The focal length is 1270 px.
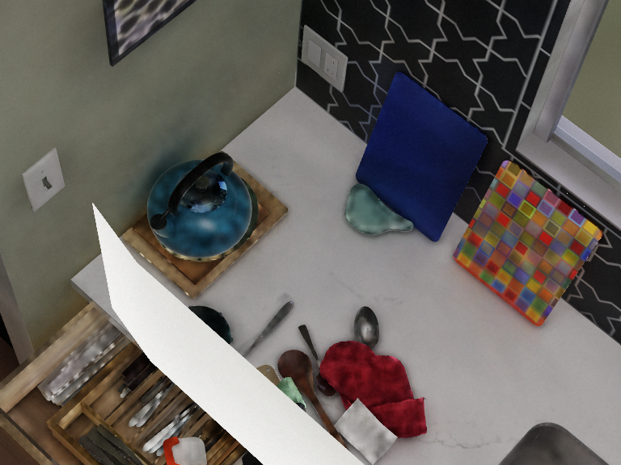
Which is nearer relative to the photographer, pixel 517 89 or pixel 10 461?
pixel 517 89

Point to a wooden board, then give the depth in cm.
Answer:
(159, 261), 253.7 cm

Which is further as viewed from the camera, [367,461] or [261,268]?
[261,268]

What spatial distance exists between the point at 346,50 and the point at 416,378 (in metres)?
0.659

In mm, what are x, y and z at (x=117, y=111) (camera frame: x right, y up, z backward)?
(-337, 211, -2225)

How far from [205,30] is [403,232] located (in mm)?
620

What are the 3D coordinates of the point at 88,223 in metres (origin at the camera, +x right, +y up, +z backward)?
(-0.422, 0.018, -2.422)

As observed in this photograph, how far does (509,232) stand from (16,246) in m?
0.924

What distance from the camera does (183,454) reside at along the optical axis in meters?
2.511

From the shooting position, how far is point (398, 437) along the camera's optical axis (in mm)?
2378

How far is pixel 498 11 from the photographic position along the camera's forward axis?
2096 millimetres

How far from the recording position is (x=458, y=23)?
2194 mm

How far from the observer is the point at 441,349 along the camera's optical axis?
2493 millimetres

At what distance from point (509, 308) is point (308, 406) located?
0.456 metres

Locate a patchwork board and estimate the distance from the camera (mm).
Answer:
(516, 232), 2435 mm

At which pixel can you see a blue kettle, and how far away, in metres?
(192, 215), 2.427 metres

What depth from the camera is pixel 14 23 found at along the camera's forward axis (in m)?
1.818

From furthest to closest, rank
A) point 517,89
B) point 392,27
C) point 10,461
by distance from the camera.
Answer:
point 10,461 > point 392,27 > point 517,89

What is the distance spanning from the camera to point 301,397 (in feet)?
7.641

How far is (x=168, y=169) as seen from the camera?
2.513 m

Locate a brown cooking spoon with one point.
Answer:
[302, 366]
